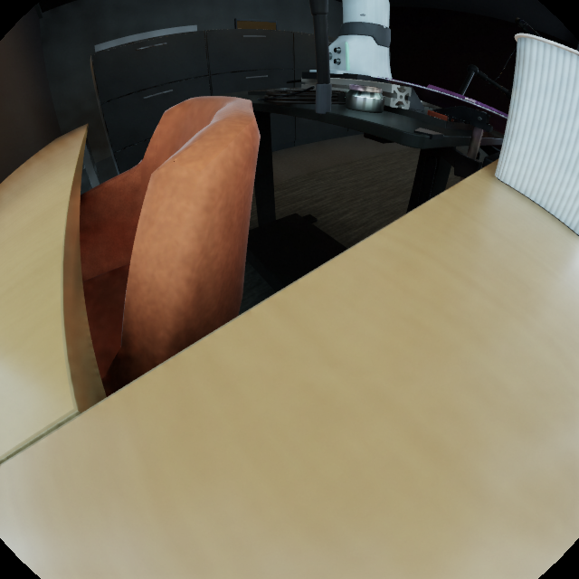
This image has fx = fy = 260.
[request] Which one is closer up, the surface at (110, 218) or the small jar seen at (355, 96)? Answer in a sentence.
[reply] Weighing the surface at (110, 218) against the small jar seen at (355, 96) for camera distance, the nearer is the small jar seen at (355, 96).
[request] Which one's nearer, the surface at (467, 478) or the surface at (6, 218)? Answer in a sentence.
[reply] Of the surface at (6, 218) and the surface at (467, 478), the one nearer the lens is the surface at (467, 478).
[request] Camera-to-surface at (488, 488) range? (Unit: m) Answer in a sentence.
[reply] The estimated depth of the surface at (488, 488) from the camera is 0.041 metres.
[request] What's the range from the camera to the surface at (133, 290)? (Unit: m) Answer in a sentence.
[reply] The range from the camera to the surface at (133, 290) is 0.139 metres.
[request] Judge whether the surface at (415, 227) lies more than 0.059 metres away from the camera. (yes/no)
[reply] yes
